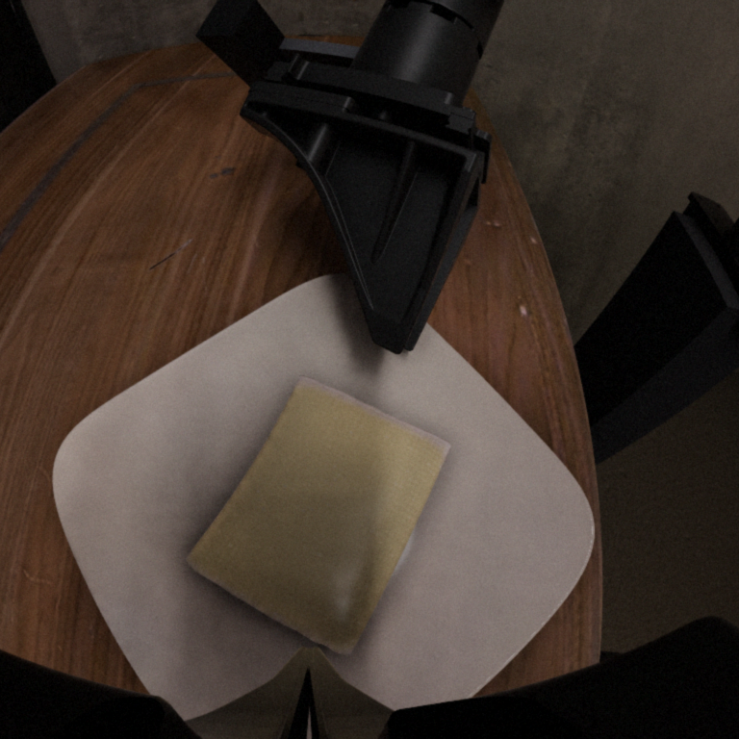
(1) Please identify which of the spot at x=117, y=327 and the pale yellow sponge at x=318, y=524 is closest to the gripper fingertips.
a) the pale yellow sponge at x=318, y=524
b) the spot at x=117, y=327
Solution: a
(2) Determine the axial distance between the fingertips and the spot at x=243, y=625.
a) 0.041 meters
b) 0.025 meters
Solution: a
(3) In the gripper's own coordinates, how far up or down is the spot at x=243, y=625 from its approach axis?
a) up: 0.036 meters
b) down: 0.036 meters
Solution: b
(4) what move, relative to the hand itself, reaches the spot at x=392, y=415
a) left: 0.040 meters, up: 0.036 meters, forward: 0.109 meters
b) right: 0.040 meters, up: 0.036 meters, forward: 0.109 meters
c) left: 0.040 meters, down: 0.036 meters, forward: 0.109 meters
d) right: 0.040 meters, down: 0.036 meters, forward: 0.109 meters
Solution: b
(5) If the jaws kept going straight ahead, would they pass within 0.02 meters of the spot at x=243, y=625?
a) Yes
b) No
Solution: b
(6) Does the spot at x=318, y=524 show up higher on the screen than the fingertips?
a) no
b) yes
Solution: b
